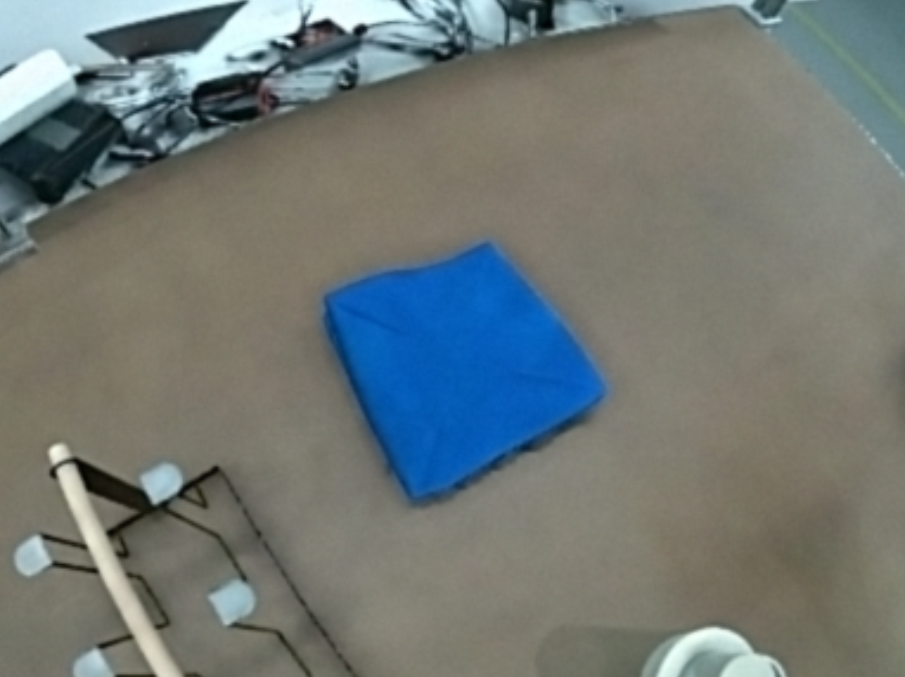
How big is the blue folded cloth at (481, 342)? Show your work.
Physical span ≈ 18.4 cm
Endpoints: (360, 406), (549, 307)
Span in pixels = sqrt((549 - 360)^2 + (406 - 307)^2) = 213 px
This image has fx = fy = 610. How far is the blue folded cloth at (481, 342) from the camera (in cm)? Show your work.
Depth = focal length * physical span / span in pixels = 610 * 18.4 / 213 = 52.7 cm
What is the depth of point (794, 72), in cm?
89.3
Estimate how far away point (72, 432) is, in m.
0.44
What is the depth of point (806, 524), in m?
0.53
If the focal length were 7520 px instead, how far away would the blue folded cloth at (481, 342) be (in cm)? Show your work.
Depth = focal length * physical span / span in pixels = 7520 * 18.4 / 213 = 649.6 cm
